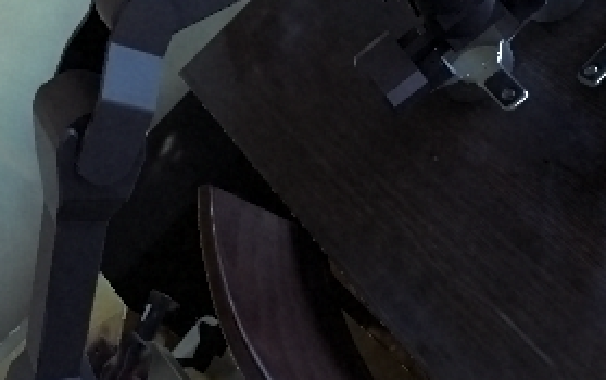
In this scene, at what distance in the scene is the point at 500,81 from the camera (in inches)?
29.16

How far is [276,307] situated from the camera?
74.5 centimetres

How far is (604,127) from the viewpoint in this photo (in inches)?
28.08

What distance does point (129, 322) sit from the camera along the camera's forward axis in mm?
2053

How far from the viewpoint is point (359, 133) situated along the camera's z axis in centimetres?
87.3

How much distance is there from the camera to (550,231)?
68.7 centimetres

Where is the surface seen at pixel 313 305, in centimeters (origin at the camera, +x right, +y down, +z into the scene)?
(1.1, 12.0, 79.9)

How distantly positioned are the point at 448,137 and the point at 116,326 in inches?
16.11

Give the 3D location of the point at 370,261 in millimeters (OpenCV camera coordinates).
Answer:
(67, 73, 774)

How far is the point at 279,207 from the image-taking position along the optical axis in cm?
182.8

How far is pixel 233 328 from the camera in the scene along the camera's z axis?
0.673 metres

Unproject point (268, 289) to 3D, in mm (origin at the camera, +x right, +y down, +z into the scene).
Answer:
(-34, 99, 756)

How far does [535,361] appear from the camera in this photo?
63.3 cm
